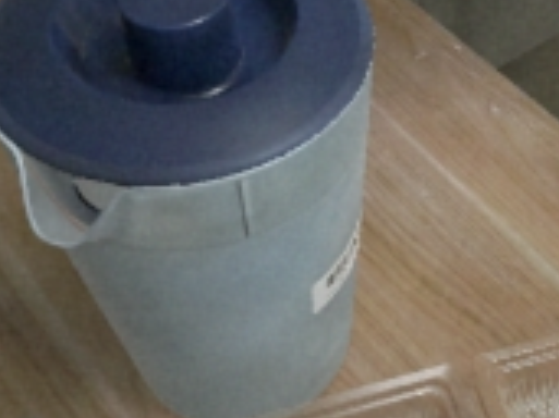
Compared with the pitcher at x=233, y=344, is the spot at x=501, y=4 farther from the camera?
Yes.
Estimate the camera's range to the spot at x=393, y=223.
62.7 centimeters.
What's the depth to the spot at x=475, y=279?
59.2 centimeters.
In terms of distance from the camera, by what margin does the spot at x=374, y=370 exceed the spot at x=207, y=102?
22.3 centimeters.
